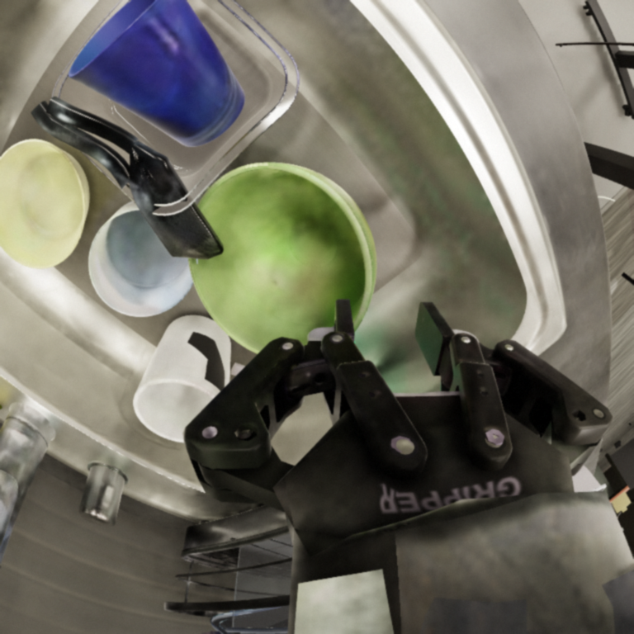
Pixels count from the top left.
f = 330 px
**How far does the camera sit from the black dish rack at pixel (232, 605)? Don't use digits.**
Twenty-one centimetres.

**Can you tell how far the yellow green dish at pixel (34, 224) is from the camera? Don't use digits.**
Twenty-three centimetres.

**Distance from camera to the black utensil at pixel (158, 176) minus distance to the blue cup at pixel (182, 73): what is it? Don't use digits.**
Five centimetres.

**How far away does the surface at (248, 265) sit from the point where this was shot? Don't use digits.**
Twenty-nine centimetres.

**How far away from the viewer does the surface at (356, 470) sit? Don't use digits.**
Seven centimetres.

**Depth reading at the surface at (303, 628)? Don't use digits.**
Three centimetres.

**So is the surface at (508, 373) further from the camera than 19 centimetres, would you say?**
No.

